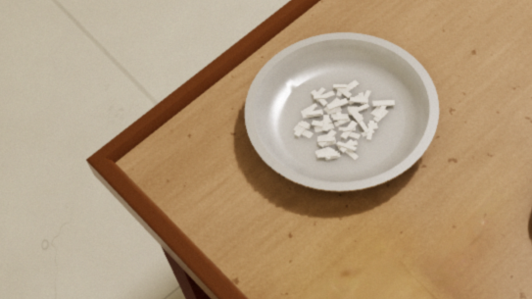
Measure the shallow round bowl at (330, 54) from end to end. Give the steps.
Actual size: about 20.9 cm
Opposite edges: (245, 112), (438, 112)
Apparent size = 438 - 245 = 193 px
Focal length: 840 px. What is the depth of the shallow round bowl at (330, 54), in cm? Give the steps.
Distance = focal length * actual size / apparent size = 840 * 20.9 / 193 = 91.0 cm
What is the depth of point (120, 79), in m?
1.733
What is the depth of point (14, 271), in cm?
150.4
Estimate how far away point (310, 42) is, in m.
0.980
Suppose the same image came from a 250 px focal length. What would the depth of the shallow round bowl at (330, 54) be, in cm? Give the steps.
Distance = focal length * actual size / apparent size = 250 * 20.9 / 193 = 27.1 cm
